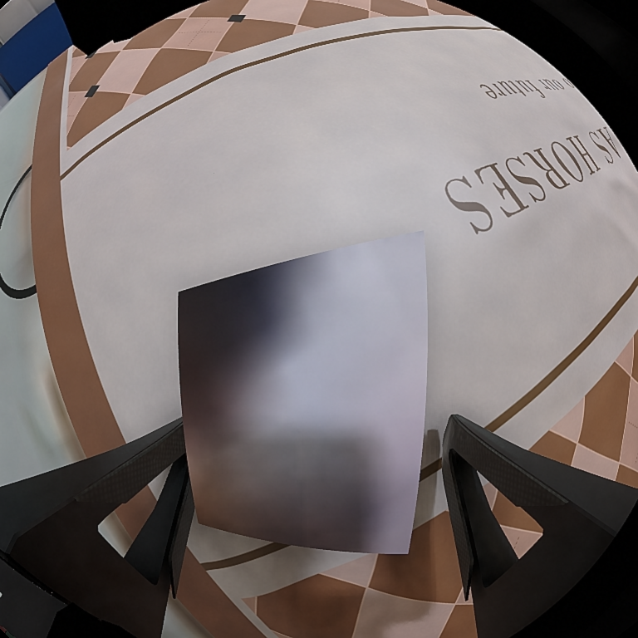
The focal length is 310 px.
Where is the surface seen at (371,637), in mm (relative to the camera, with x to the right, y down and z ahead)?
(26, 157, 91)

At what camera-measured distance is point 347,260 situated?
2.71 inches

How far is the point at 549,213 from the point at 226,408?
0.168 m

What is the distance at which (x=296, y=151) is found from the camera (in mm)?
125

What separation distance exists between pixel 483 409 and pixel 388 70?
7.34 inches

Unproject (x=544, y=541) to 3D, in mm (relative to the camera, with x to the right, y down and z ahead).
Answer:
(47, 46, 39)

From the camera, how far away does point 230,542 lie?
0.327ft

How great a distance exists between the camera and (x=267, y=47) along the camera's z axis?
0.456 ft

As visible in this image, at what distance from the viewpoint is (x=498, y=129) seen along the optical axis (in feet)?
0.426

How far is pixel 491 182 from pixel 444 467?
0.128m

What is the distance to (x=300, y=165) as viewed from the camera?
0.124m

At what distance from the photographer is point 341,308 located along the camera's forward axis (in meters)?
0.068

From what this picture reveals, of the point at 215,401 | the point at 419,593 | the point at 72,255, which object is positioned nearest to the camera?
the point at 215,401

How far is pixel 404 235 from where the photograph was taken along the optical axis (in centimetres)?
7.0

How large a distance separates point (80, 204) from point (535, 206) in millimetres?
238

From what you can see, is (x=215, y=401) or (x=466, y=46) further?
(x=466, y=46)
